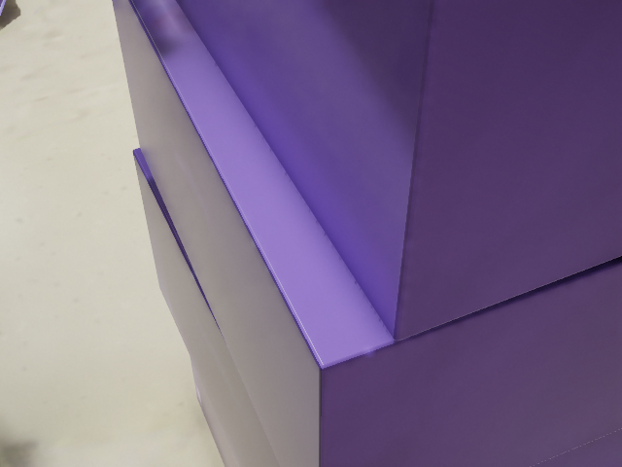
Input: What's the range from the camera to point column 160, row 338?
(A) 318.3 cm
(B) 164.3 cm
(C) 43.8 cm
(D) 84.8 cm
Output: (C) 43.8 cm
Input: For point column 474, row 254 and point column 618, row 421, whose distance to the camera is larger?
(A) point column 474, row 254
(B) point column 618, row 421
Output: (B) point column 618, row 421
Input: Assess if point column 500, row 317 is at a larger distance from the camera than point column 8, row 17.
(A) Yes
(B) No
Output: (B) No
Input: Give the depth of point column 385, row 273 relative to the camera.
(A) 14.6 cm
(B) 3.3 cm
(C) 1.6 cm
(D) 7.0 cm
Output: (A) 14.6 cm
Input: Camera-to-point column 512, row 369 range?
(A) 17.8 cm
(B) 25.1 cm
(C) 35.3 cm
Output: (A) 17.8 cm
